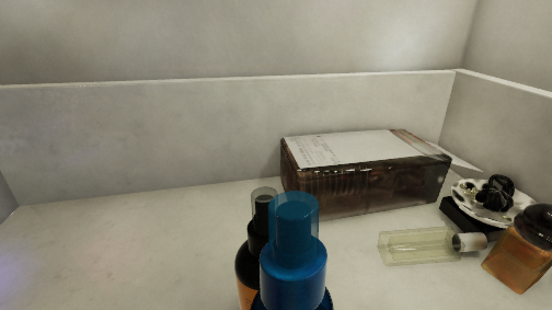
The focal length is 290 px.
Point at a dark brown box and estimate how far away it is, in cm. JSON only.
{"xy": [363, 195], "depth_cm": 35.0}
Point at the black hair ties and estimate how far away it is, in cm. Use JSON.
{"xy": [494, 204], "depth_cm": 32.3}
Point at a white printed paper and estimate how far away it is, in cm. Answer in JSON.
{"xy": [324, 153], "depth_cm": 36.9}
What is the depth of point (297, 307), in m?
0.09
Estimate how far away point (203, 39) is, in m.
0.36
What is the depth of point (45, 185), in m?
0.37
